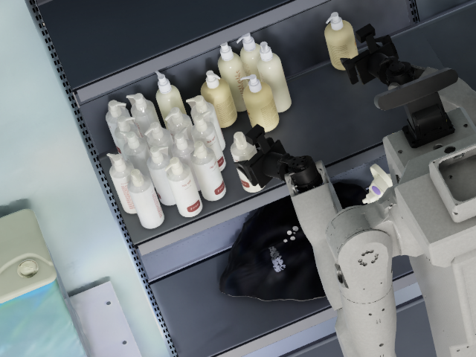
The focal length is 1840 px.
Query: What's the camera depth reading for the white pump bottle seen at column 186, row 193 in centimetres?
Result: Approx. 437 cm
Query: Estimate the white pump bottle seen at column 186, row 193's real width, not how big it looks in the image. (Unit: centimetres)
Result: Approx. 6 cm
